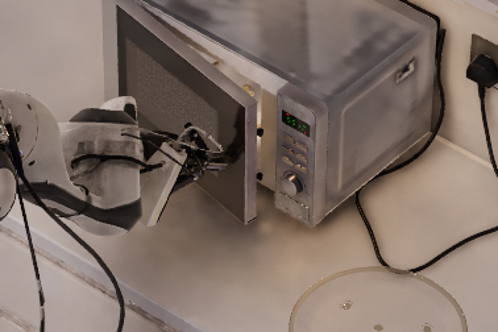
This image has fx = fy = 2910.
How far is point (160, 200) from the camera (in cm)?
431.7
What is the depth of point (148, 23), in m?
4.515
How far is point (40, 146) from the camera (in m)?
3.998
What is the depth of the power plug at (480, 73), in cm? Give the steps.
Actual span ≈ 4.9 cm
Opposite edges: (470, 63), (492, 85)
Apparent span = sqrt((492 - 470)^2 + (85 - 63)^2) = 31 px
Depth = focal length * actual span / apparent span = 2910 * 4.9 / 31 = 460.0 cm
